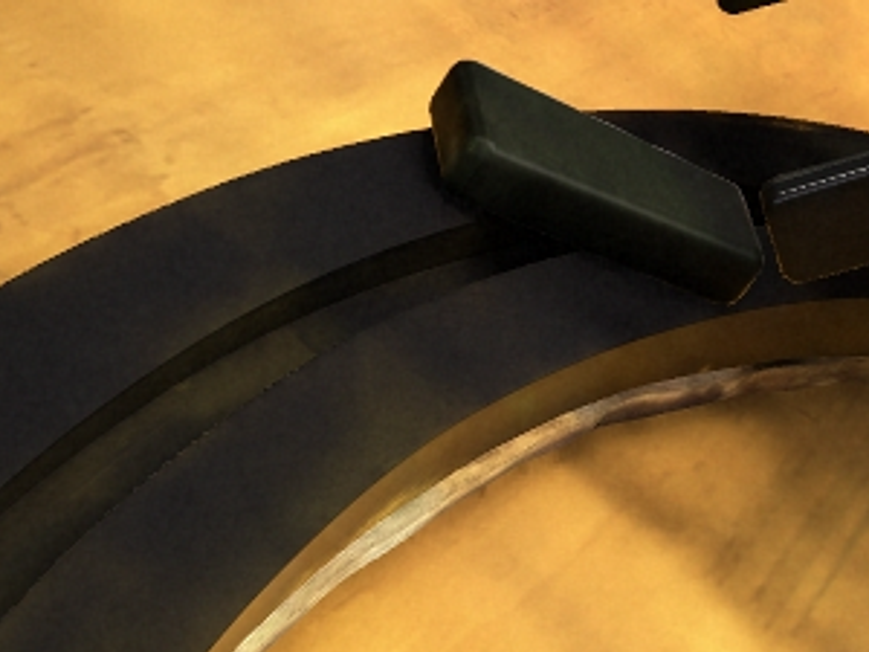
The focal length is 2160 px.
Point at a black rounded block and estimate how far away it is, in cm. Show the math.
Pixel: (705, 218)
Endpoints: (429, 111), (761, 269)
Span in pixels = sqrt((761 - 429)^2 + (269 - 111)^2) = 368 px
Actual span: about 7.5 cm
Depth = focal length * actual span / span in pixels = 2160 * 7.5 / 368 = 44.0 cm
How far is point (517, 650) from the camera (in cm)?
39.9
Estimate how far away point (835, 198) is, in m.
0.40
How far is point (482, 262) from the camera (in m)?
0.45
